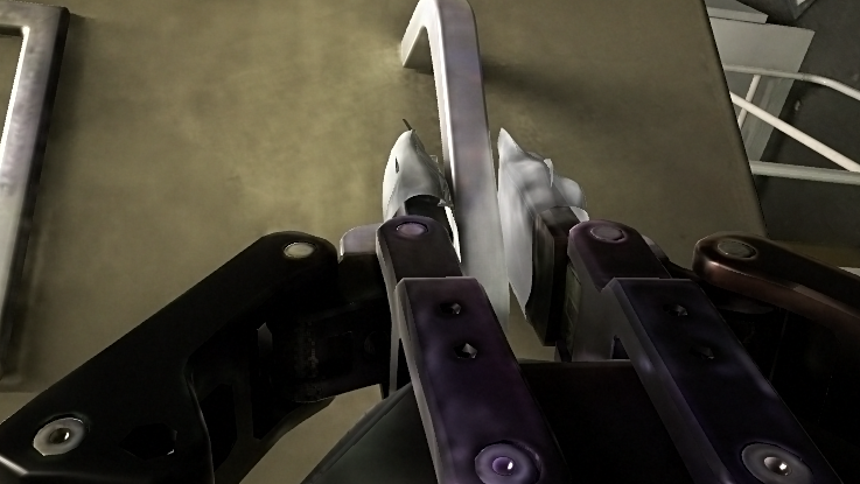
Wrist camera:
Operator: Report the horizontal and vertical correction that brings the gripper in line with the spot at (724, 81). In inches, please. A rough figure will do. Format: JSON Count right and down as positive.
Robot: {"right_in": 3, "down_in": 0}
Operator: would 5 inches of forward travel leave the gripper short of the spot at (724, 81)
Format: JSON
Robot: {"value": false}
